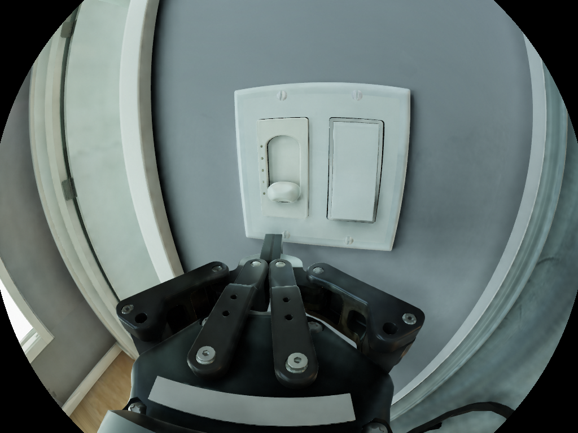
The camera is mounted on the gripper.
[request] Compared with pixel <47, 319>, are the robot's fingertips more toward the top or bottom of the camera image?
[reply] The robot's fingertips are nearer the top of the camera image than pixel <47, 319>.
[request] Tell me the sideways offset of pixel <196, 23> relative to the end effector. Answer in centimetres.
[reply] 6.4 cm left, approximately.
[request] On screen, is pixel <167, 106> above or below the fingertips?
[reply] In the image, pixel <167, 106> is above the fingertips.
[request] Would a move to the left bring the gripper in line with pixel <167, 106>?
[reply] Yes
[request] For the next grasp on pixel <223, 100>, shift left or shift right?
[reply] Hmm, left.
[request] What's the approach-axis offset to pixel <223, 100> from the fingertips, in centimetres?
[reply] About 1.6 cm, forward only.
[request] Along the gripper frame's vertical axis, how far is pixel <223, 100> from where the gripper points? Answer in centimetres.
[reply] Go 10.5 cm up.
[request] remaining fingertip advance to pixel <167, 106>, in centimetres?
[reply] Estimated 2.9 cm.
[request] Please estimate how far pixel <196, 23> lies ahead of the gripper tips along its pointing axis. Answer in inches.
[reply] 0.7 in or so.
